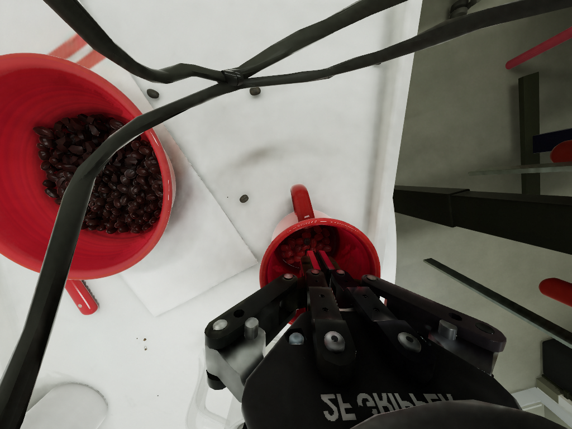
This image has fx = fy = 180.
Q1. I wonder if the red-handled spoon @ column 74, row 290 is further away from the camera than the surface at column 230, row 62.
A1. yep

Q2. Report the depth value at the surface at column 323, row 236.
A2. 20.7 centimetres

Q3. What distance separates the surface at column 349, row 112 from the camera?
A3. 18.4 centimetres

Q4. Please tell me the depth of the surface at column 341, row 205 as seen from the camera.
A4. 20.3 centimetres

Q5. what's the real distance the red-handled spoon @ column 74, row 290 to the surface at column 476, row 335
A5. 34.6 centimetres

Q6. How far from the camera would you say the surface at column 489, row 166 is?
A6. 92.8 centimetres

